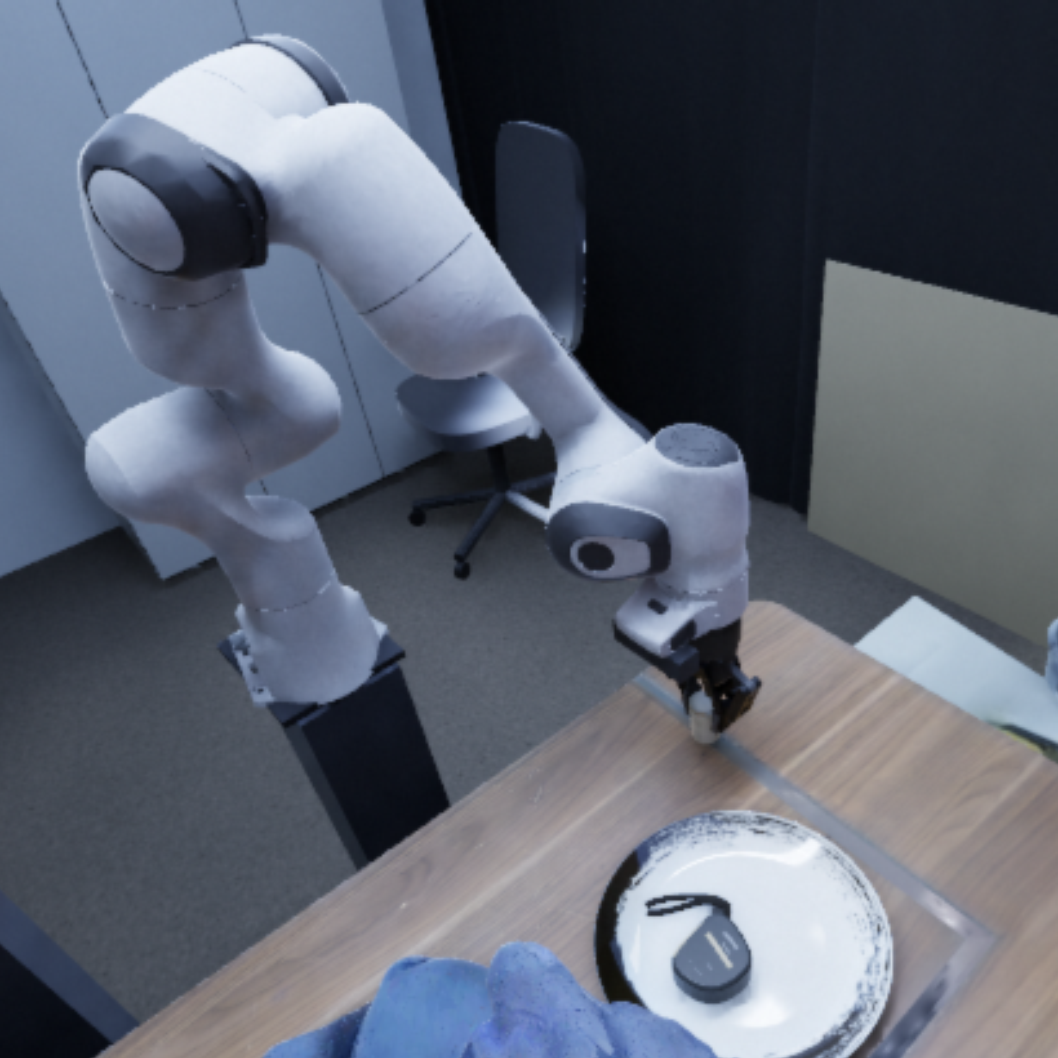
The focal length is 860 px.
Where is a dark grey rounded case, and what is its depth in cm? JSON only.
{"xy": [728, 961], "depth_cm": 72.7}
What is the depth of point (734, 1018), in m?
0.721
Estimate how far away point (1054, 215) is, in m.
1.716
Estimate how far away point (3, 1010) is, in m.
0.932
